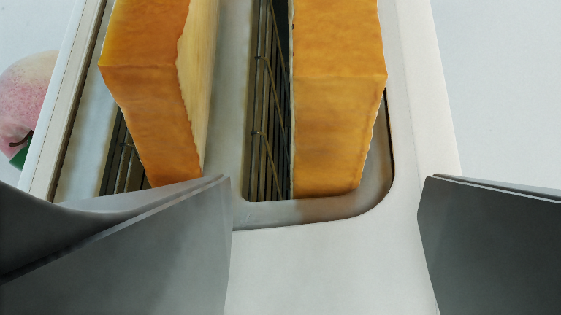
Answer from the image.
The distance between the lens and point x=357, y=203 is 150 mm.
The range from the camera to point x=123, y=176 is 194 mm.
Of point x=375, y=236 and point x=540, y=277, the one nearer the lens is point x=540, y=277.
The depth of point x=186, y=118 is 142 mm.
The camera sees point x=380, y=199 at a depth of 149 mm.
